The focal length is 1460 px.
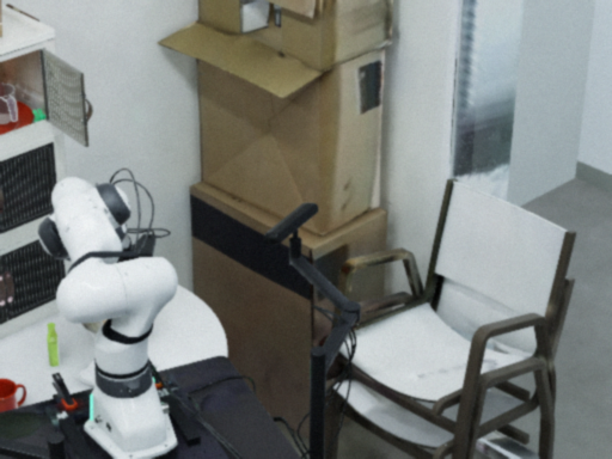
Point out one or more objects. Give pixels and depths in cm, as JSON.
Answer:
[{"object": "clamp", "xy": [60, 386], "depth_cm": 331.1}, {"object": "chair", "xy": [489, 404], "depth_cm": 430.8}]

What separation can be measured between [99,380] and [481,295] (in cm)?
164.0

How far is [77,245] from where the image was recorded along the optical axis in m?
3.09

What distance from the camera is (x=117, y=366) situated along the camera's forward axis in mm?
3079

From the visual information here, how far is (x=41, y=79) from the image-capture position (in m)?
3.81

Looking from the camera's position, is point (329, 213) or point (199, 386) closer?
point (199, 386)

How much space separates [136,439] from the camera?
308.9 cm

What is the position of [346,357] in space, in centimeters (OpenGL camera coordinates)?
(11.4, -36.5, -416.5)

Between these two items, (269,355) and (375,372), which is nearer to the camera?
(375,372)

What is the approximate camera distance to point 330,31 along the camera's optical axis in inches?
160.05

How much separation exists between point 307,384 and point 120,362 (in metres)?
1.61

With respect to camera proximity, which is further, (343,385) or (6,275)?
(343,385)

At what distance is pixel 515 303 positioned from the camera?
4.26 m

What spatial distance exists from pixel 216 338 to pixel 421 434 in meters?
0.66

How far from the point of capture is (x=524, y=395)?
166.40 inches

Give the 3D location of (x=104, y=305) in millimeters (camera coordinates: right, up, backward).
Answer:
(-411, -155, -2987)

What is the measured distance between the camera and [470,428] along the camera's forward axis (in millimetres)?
4020

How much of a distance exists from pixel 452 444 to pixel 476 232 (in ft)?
2.16
